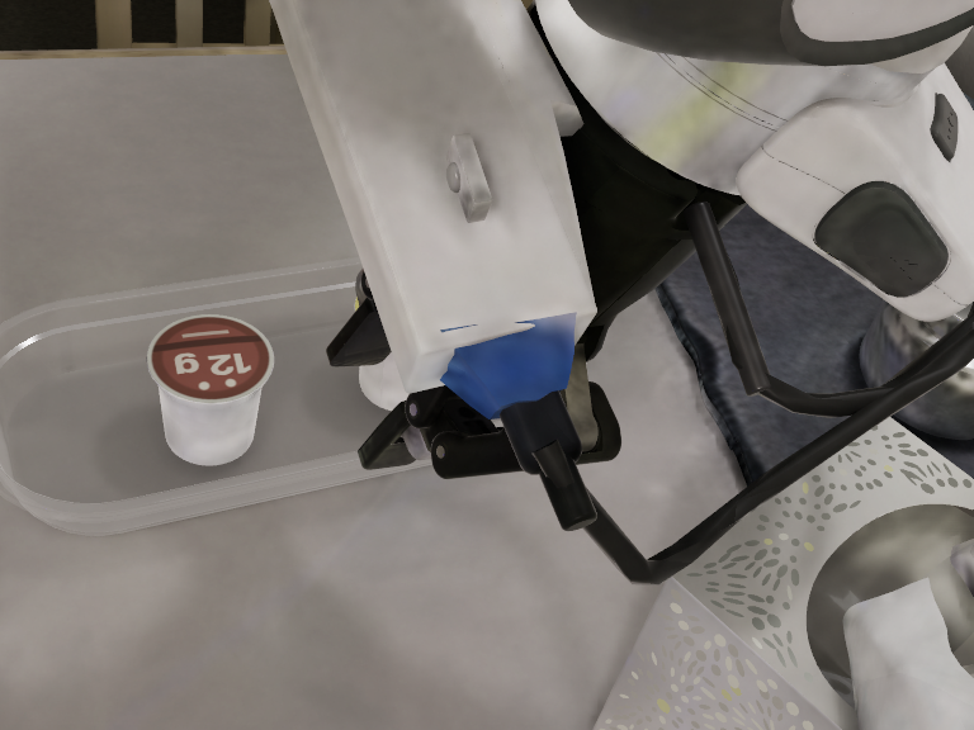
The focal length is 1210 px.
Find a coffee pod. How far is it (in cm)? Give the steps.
Position in the image: (209, 427)
Edges: (198, 315), (235, 458)
Size in pixels = √((235 − 198)² + (458 − 315)²) = 148 px
True size ≈ 6.0 cm
Distance from the camera = focal length × true size ÷ size in pixels = 1210 × 6.0 ÷ 148 = 49.1 cm
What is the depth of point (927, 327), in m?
0.551
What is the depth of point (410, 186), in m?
0.236
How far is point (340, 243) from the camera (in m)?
0.605
